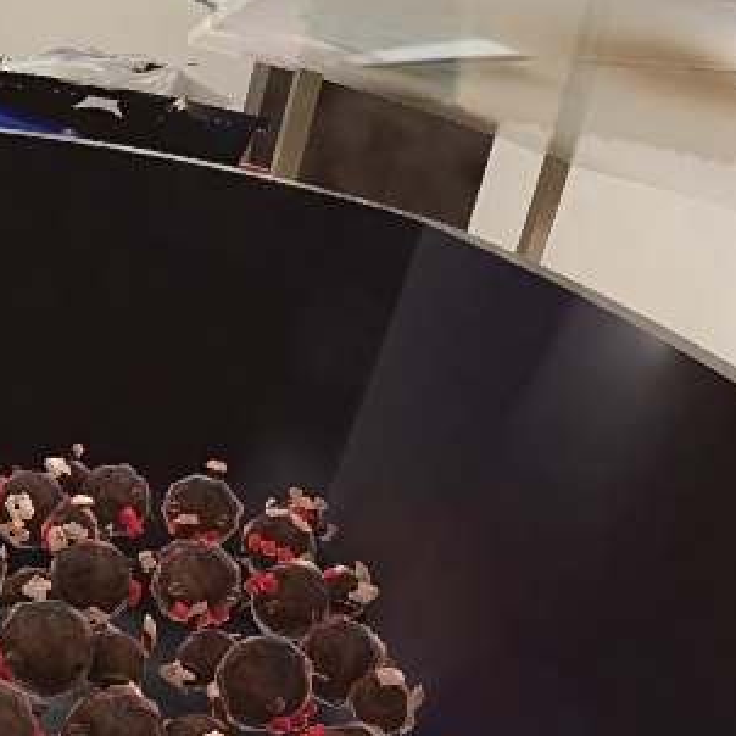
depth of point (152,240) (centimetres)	23
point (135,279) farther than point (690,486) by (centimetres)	11
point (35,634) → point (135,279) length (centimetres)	13
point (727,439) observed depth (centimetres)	12
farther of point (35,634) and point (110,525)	point (110,525)
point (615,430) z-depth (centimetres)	14
